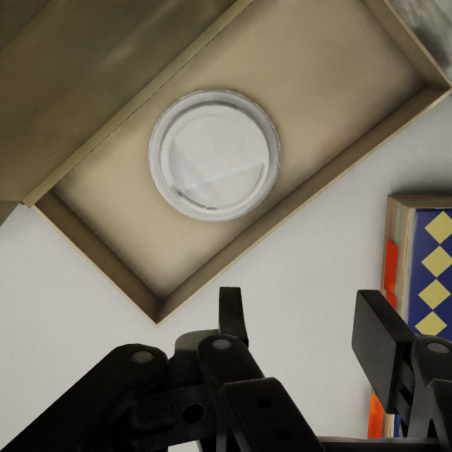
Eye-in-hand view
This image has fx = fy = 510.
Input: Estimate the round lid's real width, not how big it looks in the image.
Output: 0.091 meters
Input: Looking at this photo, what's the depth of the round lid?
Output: 0.343 meters
